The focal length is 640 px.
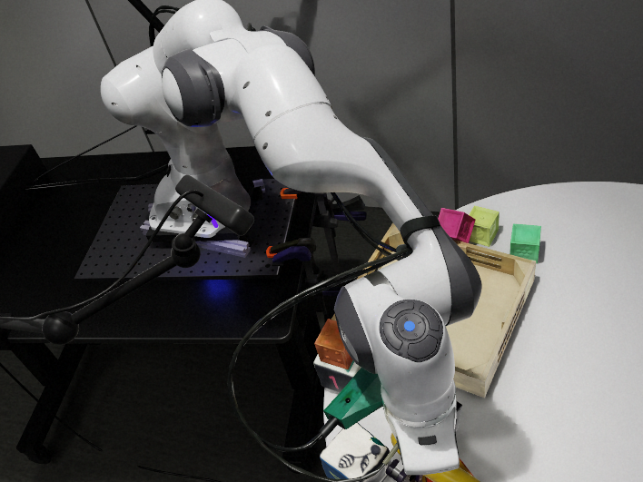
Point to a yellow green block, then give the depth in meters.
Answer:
(483,221), 1.292 meters

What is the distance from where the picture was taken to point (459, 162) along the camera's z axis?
7.309 feet

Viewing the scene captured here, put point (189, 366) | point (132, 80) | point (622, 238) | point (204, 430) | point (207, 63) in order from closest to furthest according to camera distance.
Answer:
point (207, 63)
point (132, 80)
point (622, 238)
point (204, 430)
point (189, 366)

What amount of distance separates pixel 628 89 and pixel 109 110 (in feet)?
4.834

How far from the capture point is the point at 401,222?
2.626 ft

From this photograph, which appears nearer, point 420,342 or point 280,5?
point 420,342

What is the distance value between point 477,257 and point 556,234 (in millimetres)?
184

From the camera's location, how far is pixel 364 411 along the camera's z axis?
80.8 cm

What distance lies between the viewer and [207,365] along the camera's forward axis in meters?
2.135

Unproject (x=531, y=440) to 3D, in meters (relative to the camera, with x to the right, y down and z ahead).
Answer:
(0.336, 0.319, 1.017)

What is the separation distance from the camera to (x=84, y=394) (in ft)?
7.020

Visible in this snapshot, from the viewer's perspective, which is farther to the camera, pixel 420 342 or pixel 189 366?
pixel 189 366

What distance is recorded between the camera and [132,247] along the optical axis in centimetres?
144.7

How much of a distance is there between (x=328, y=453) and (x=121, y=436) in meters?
1.242

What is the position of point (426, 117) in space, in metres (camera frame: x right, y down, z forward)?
(0.349, -0.410, 2.131)

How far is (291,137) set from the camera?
769 mm

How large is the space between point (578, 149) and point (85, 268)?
5.003 feet

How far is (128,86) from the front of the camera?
1.114 metres
